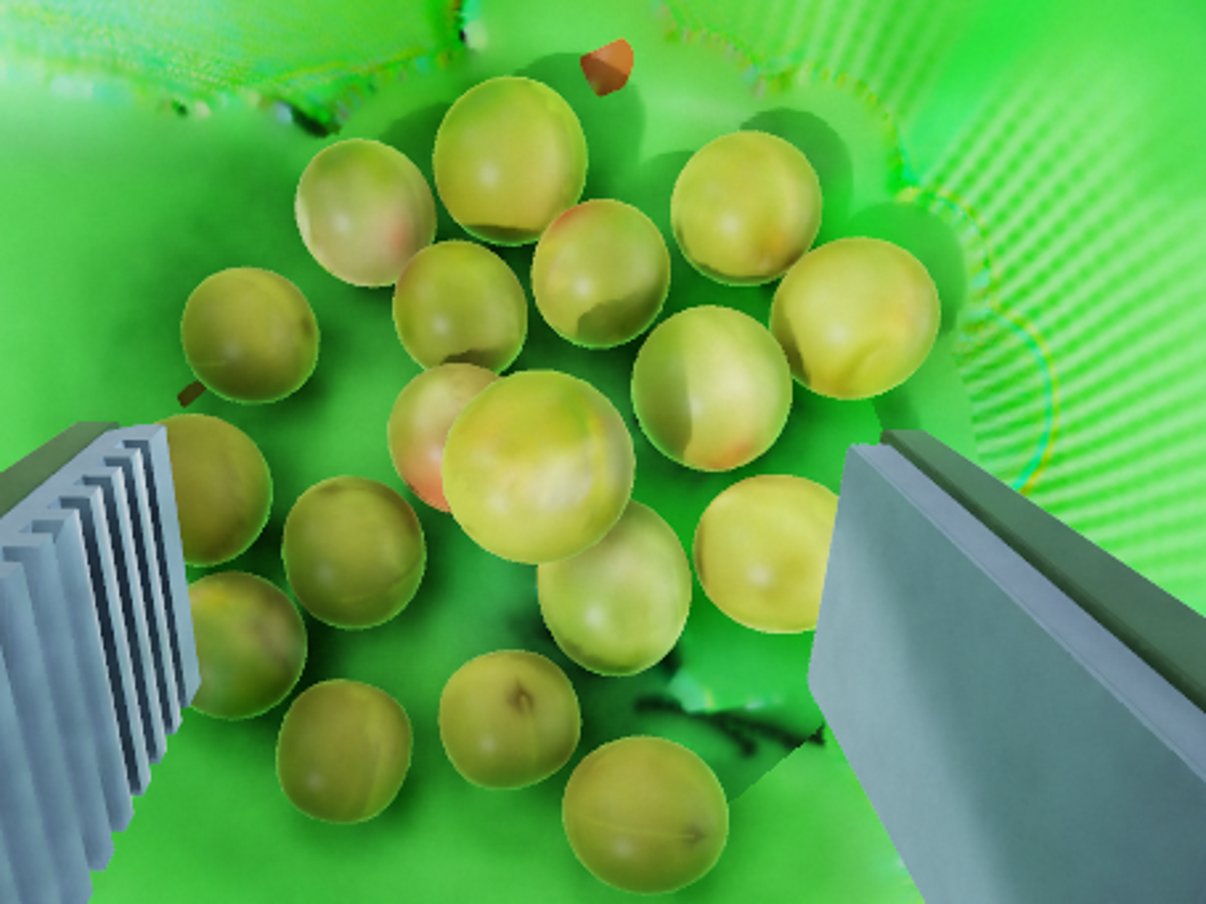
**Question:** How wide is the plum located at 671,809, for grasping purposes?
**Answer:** Approx. 32 millimetres

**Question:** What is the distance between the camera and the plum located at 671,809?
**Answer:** Approx. 184 millimetres

